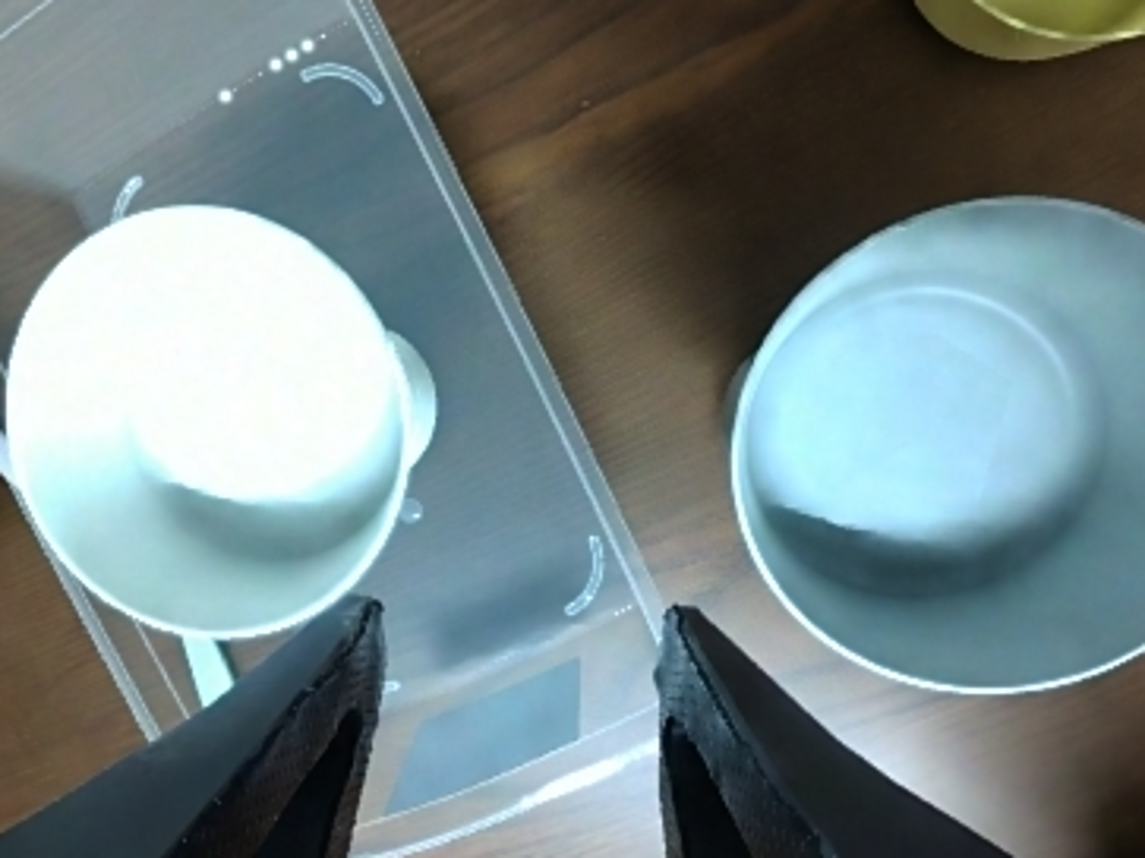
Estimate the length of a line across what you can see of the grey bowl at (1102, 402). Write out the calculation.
Physical span ≈ 12.0 cm
Edges: (1006, 195), (1006, 693)
Span in pixels = 693 - 195 = 498 px
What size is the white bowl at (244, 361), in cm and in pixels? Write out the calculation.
Physical span ≈ 12.1 cm
Edges: (209, 205), (209, 636)
Span in pixels = 636 - 205 = 431 px
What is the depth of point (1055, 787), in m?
0.302
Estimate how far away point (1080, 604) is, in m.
0.183
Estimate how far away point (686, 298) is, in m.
0.299
